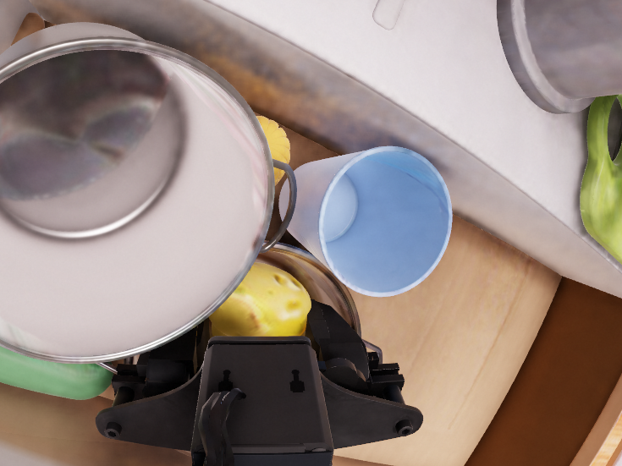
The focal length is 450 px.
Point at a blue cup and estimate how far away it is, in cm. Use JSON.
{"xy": [363, 199], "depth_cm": 19.1}
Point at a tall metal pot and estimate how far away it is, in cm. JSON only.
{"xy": [101, 205], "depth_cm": 17.2}
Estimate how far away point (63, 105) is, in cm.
14.5
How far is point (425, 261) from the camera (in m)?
0.142
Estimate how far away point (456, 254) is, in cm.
21.5
